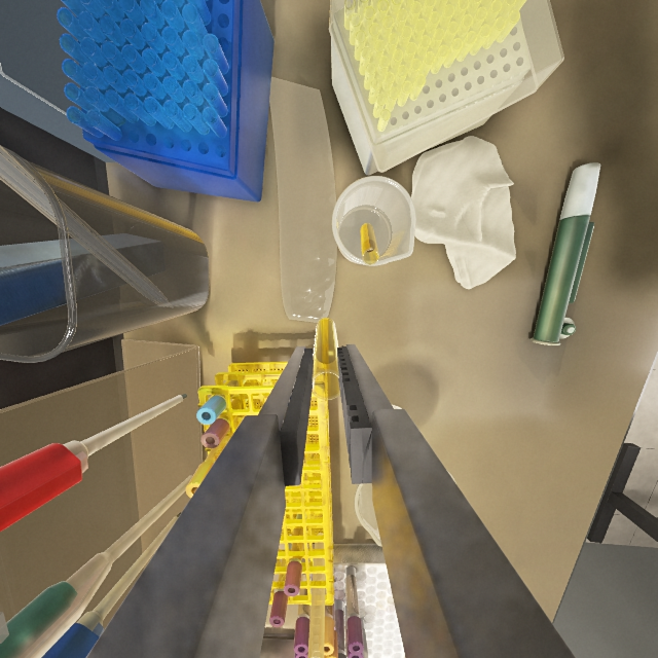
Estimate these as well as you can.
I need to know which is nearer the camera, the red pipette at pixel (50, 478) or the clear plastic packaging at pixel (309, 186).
The red pipette.
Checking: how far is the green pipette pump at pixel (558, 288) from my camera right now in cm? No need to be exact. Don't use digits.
Twenty-three centimetres.
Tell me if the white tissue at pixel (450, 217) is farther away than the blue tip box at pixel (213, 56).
Yep.
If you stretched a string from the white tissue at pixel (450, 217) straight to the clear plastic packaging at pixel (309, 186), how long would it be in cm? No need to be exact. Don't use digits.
Fourteen centimetres.
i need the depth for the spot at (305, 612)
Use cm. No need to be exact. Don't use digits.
Twenty-five centimetres.
